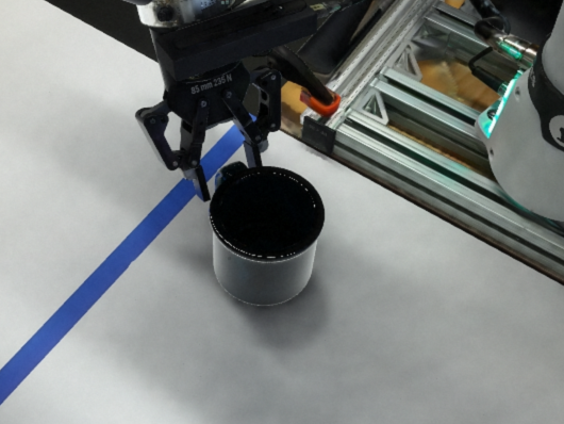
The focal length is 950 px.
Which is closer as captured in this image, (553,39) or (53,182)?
(553,39)

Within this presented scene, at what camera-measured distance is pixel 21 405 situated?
0.833 m

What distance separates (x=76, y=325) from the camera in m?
0.881

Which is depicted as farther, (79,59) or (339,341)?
(79,59)

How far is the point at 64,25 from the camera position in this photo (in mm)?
1102

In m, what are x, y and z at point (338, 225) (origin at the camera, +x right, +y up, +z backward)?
(0.058, -0.013, -0.965)

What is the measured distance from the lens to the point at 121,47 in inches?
42.82

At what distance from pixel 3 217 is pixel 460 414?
0.479 metres

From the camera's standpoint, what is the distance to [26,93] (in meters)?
1.039

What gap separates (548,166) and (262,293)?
289 millimetres

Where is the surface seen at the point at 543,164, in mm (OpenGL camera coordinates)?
(242, 44, -886)

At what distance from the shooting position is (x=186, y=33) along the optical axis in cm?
76.4

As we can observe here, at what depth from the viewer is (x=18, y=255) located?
0.921 meters

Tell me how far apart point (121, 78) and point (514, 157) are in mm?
438

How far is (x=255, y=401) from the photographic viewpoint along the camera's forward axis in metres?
0.850

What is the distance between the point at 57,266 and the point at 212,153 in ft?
0.670

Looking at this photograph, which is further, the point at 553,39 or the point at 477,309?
the point at 477,309

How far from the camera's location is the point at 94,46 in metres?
1.086

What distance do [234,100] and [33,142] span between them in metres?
0.257

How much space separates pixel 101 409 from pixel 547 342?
0.418 meters

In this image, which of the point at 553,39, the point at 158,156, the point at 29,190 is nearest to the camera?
the point at 553,39

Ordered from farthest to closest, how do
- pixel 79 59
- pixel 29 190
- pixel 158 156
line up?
pixel 79 59 > pixel 29 190 > pixel 158 156

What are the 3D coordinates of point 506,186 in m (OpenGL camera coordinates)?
(0.219, 0.024, -0.933)
